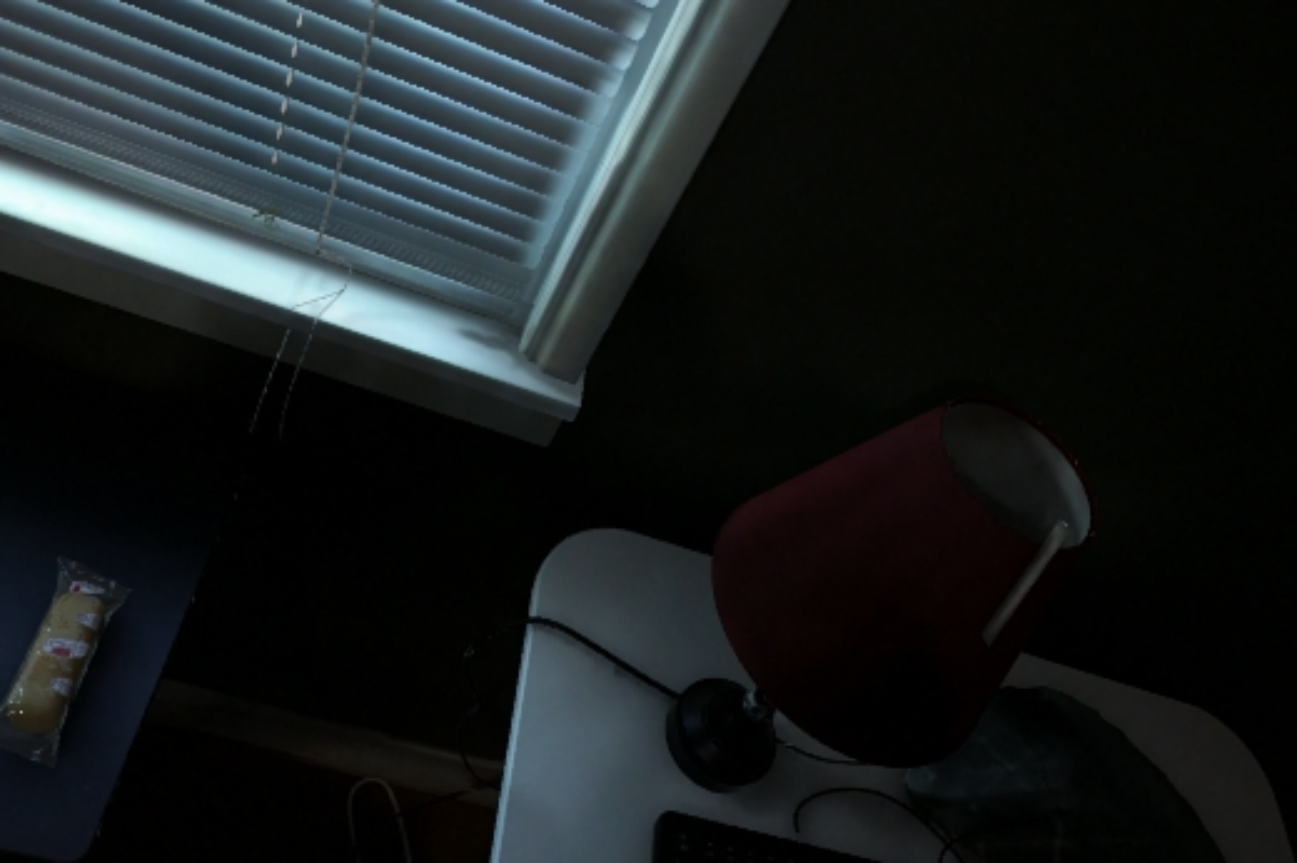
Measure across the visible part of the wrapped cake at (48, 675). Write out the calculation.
Real size ≈ 13.7 cm
Edge pixels: (12, 750), (98, 574)
Size in pixels = sqrt((98 - 12)^2 + (750 - 574)^2) = 196 px
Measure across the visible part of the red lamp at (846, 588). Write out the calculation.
Real size ≈ 18.9 cm
Edge pixels: (729, 516), (1000, 683)
Size in pixels = sqrt((1000 - 729)^2 + (683 - 516)^2) = 318 px
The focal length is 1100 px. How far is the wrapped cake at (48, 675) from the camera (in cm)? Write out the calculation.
Distance = focal length * real size / size in pixels = 1100 * 13.7 / 196 = 76.9 cm
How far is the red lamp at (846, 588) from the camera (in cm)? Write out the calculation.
Distance = focal length * real size / size in pixels = 1100 * 18.9 / 318 = 65.4 cm
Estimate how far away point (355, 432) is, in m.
0.958
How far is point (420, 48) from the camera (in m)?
0.657
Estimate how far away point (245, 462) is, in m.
0.922
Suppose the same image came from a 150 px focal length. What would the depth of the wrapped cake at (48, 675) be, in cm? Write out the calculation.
Distance = focal length * real size / size in pixels = 150 * 13.7 / 196 = 10.5 cm
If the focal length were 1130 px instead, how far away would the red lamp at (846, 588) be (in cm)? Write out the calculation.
Distance = focal length * real size / size in pixels = 1130 * 18.9 / 318 = 67.2 cm
